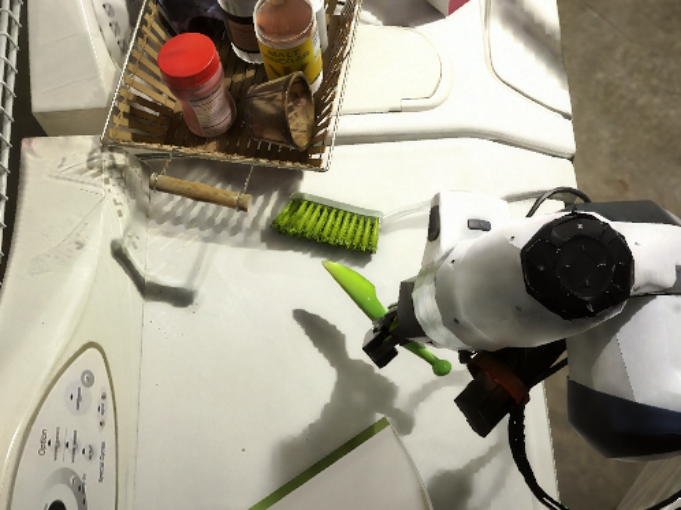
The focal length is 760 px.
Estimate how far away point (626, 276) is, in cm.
46.9
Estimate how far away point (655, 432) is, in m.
0.501
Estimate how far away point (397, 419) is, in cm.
84.1
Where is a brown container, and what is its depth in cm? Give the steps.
Pixel: (290, 121)
Endpoints: (279, 78), (279, 144)
Size in the image = 144 - 78 = 66 px
Actual size ~ 7.5 cm
Distance from the camera = focal length * actual size / size in the image = 760 * 7.5 / 66 = 86.4 cm
